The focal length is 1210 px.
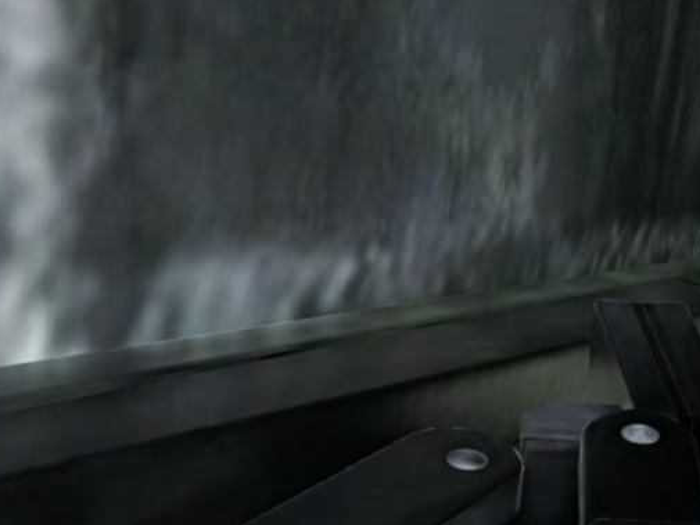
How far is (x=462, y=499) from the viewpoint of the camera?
0.363 ft

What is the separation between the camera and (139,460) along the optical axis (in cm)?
12.6

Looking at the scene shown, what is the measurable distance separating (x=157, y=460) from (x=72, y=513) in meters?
0.011

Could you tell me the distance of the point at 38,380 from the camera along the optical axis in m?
0.139

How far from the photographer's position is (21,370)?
14.2 cm

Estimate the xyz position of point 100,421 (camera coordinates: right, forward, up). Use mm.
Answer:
(-26, 131, -17)

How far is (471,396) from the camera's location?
18.4 cm

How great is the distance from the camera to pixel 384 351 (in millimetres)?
183

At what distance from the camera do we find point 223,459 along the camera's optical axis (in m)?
0.137

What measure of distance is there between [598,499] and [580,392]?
11.0cm

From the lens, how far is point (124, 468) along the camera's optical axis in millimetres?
124

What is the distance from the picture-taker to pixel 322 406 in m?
0.151

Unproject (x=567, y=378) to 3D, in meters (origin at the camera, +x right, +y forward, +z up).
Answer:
(0.039, 0.213, -0.021)

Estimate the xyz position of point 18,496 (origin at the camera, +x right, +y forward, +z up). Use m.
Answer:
(-0.030, 0.114, -0.022)
